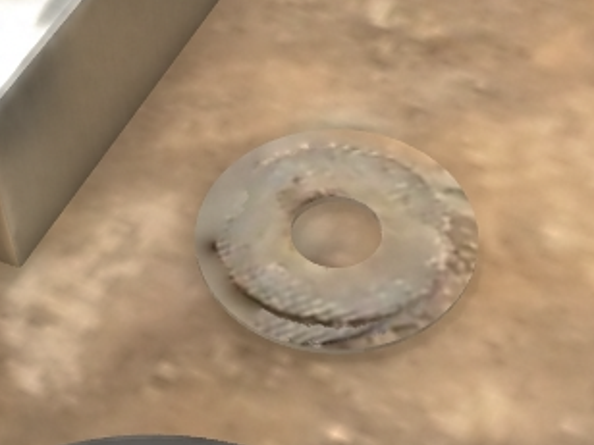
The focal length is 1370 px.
i need the depth for pixel x=149, y=24
Report lengths in centimeters. Tell me briefly.
Answer:
Estimated at 39.3cm.
What distance is pixel x=70, y=180 from the camera at in centimeters? Tell me briefly.
Answer:
37.8cm or so.
Depth estimate for the grey worn disc at x=446, y=232, please. Report lengths in centimeters. Tell me briefly.
Answer:
Somewhere near 37.2cm.
